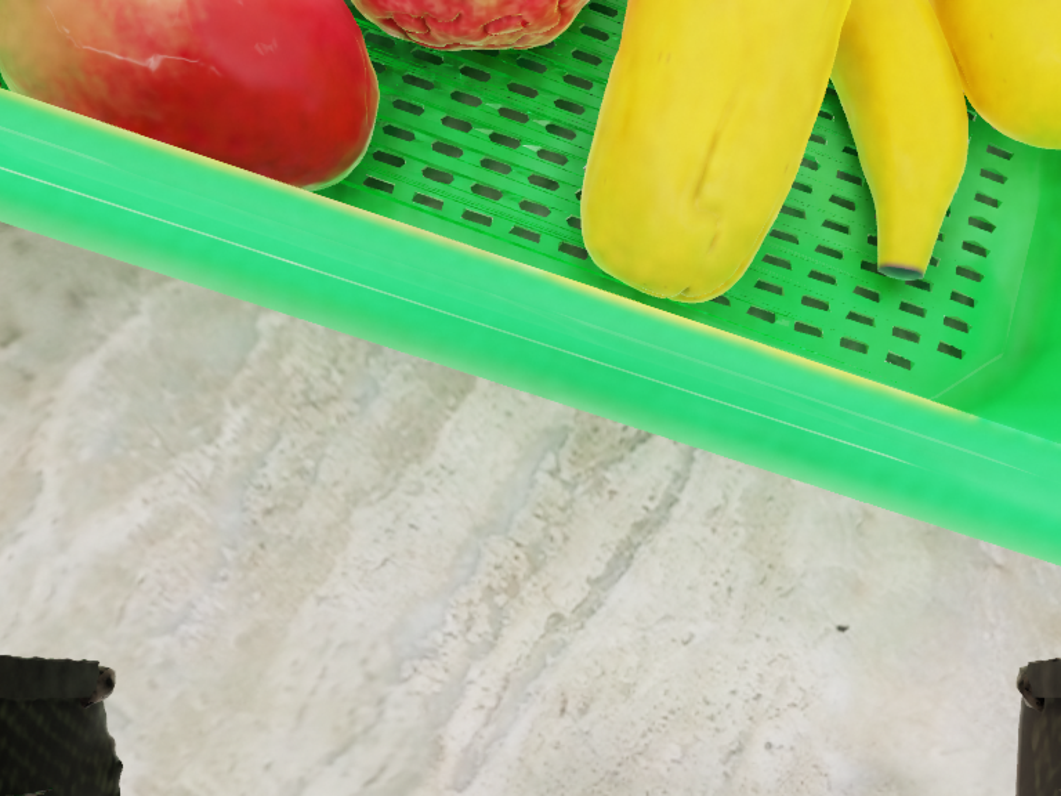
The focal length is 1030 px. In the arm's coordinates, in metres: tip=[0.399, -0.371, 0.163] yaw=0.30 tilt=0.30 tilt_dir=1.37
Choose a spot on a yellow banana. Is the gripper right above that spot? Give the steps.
Yellow banana: at (915, 84)
Spot straight below the gripper: (516, 644)
Error right in the picture ≈ 0.085 m
Error up in the picture ≈ 0.123 m
Picture right, in the arm's axes = (cos(yaw), sin(yaw)) = (cos(0.30), sin(0.30)) = (0.955, 0.296)
Picture up, in the arm's axes = (-sin(yaw), cos(yaw)) = (-0.296, 0.955)
Move = error right × picture right + error up × picture up = 0.085 × (0.955, 0.296) + 0.123 × (-0.296, 0.955) = (0.045, 0.143) m
Goal = tip + move = (0.399, -0.371) + (0.045, 0.143) = (0.444, -0.228) m
Length of the move = √(0.045² + 0.143²) = 0.150 m
Lined up (within 0.02 m)? 0.150 ≥ 0.02, so no
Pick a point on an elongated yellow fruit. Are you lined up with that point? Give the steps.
Elongated yellow fruit: at (750, 67)
Spot straight below the gripper: (516, 644)
Error right in the picture ≈ 0.040 m
Error up in the picture ≈ 0.109 m
Picture right, in the arm's axes = (cos(yaw), sin(yaw)) = (cos(0.30), sin(0.30)) = (0.955, 0.296)
Picture up, in the arm's axes = (-sin(yaw), cos(yaw)) = (-0.296, 0.955)
Move = error right × picture right + error up × picture up = 0.040 × (0.955, 0.296) + 0.109 × (-0.296, 0.955) = (0.006, 0.116) m
Goal = tip + move = (0.399, -0.371) + (0.006, 0.116) = (0.405, -0.255) m
Length of the move = √(0.006² + 0.116²) = 0.116 m
Lined up (within 0.02 m)? 0.116 ≥ 0.02, so no
